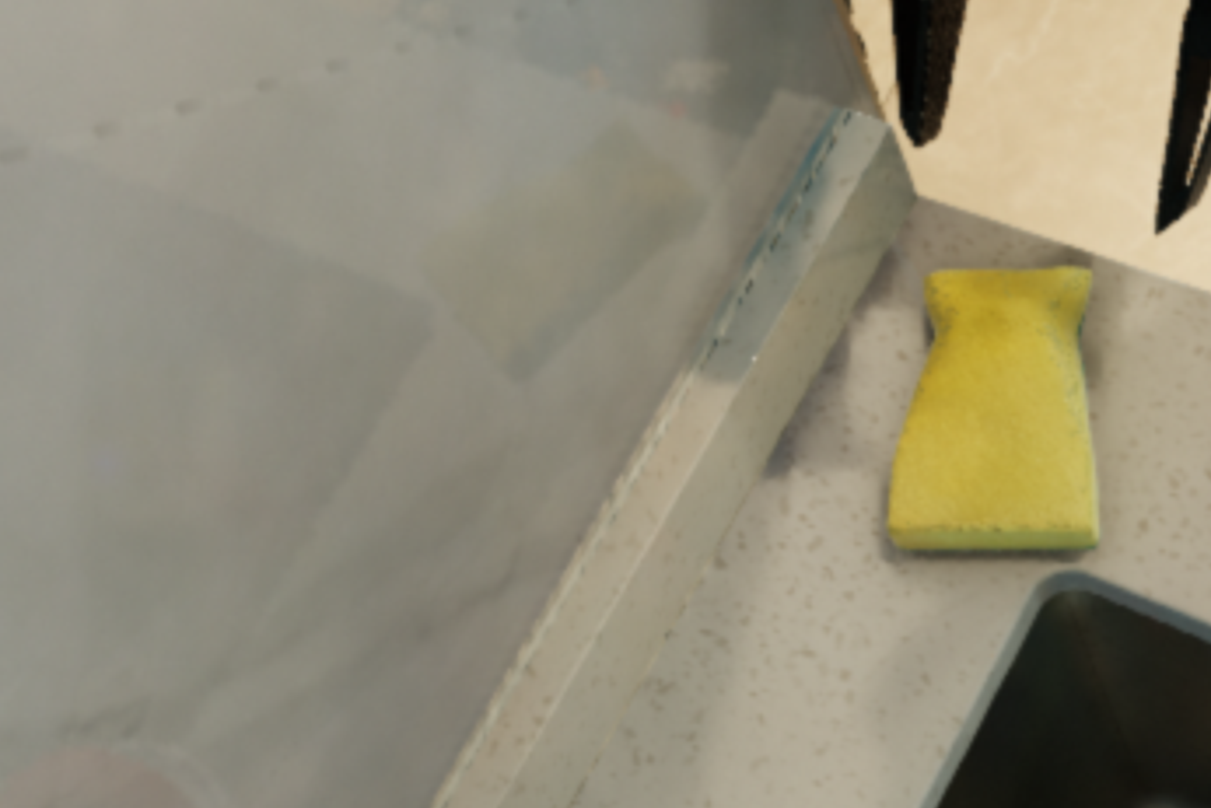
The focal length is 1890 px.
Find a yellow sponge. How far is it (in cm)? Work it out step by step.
Position in the image: (981, 438)
Opposite edges: (987, 269), (993, 548)
Size in the image = √((993 − 987)² + (548 − 269)²) = 279 px
Real size ≈ 9.0 cm
Depth = focal length × real size ÷ size in the image = 1890 × 9.0 ÷ 279 = 61.0 cm
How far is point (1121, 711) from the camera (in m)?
0.67
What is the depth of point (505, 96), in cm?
46.2
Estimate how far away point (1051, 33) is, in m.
1.65
